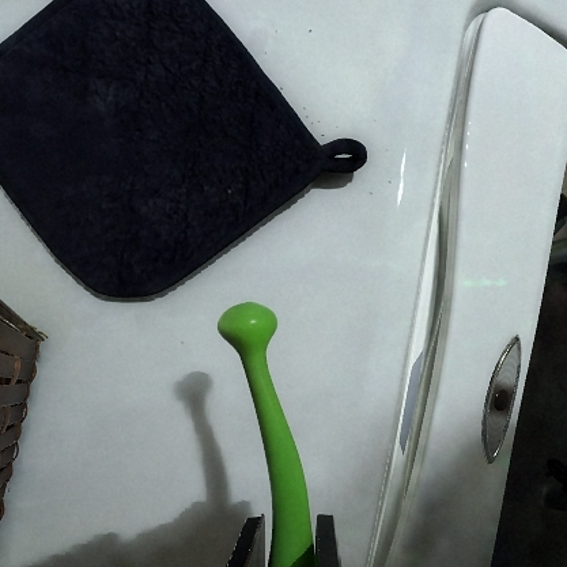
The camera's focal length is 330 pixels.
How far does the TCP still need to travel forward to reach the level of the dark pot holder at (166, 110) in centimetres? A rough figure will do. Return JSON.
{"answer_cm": 6}
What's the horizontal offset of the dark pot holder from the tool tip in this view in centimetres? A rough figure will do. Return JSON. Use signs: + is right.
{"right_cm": -7}
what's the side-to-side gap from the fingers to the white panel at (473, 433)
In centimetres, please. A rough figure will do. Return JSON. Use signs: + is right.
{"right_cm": 13}
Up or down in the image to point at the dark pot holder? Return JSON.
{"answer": "up"}
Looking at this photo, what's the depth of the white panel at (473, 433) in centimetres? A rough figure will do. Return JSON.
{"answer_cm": 24}
